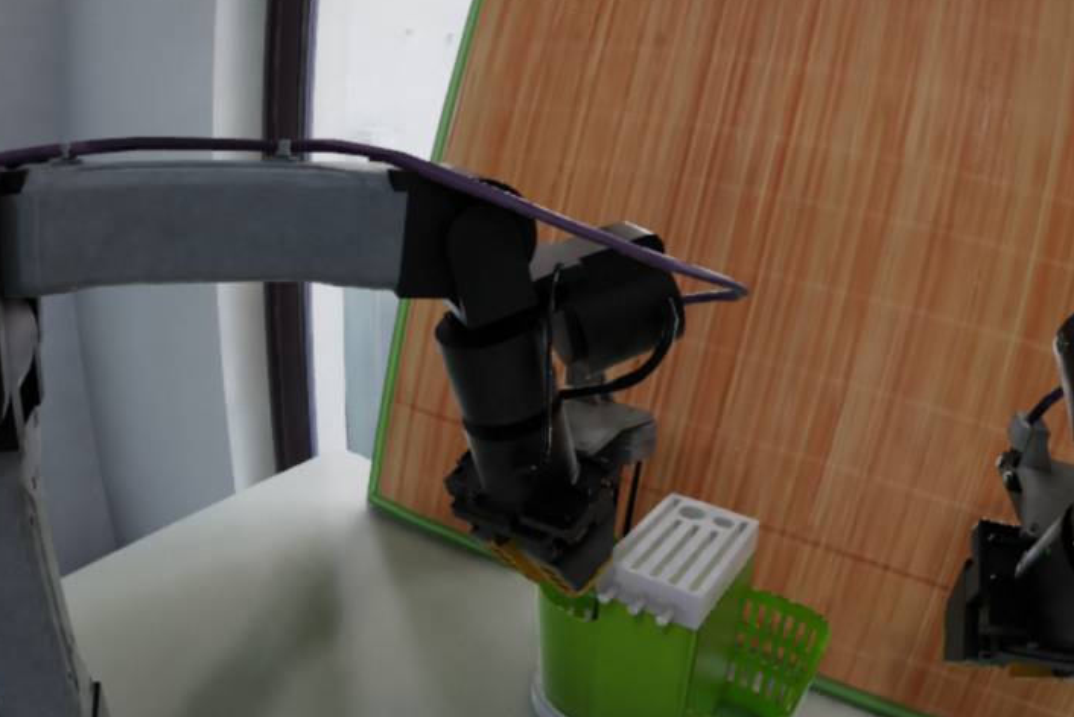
To fit around the white cutlery insert, the fingers should spread 8 cm.
Straight-line distance, the green cutlery caddy at <616, 697> to the white cutlery insert at <662, 565>: 12 cm.
The distance from the camera to the green cutlery caddy at <616, 697> is 59 cm.
